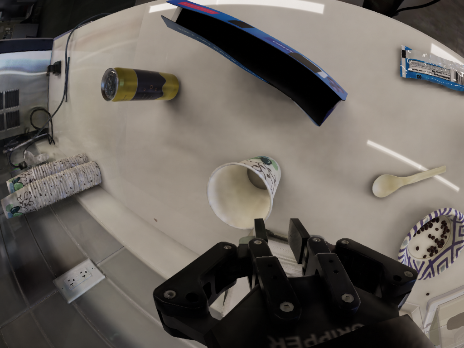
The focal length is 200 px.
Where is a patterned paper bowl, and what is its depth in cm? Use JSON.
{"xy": [446, 254], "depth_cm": 19.8}
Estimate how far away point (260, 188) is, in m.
0.346
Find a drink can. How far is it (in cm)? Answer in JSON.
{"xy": [167, 87], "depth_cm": 33.4}
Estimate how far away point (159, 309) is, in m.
0.068
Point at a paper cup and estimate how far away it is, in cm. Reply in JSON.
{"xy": [257, 178], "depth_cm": 34.3}
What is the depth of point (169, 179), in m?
0.446
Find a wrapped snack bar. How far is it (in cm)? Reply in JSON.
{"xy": [422, 65], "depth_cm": 16.2}
